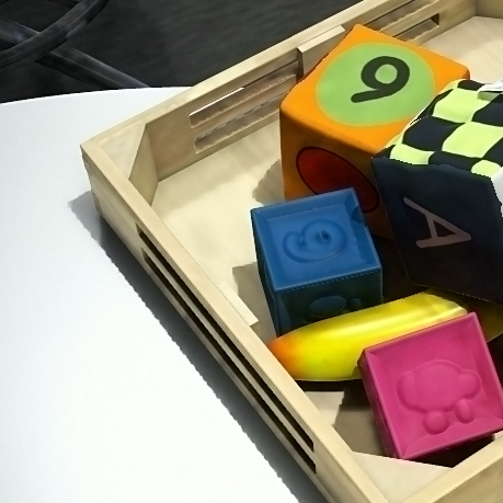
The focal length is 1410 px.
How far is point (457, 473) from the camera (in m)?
0.617
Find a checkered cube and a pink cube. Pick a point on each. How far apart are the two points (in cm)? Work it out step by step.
Checkered cube: at (494, 191), depth ≈ 62.8 cm
Pink cube: at (431, 384), depth ≈ 63.1 cm
Difference across the image ≈ 9.0 cm
Depth difference = 63.1 - 62.8 = 0.3 cm
Total distance = √(difference across the image² + depth difference²) = √(9.0² + 0.3²) = 9.0 cm
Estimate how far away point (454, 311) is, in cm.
68.7
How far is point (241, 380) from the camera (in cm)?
70.1
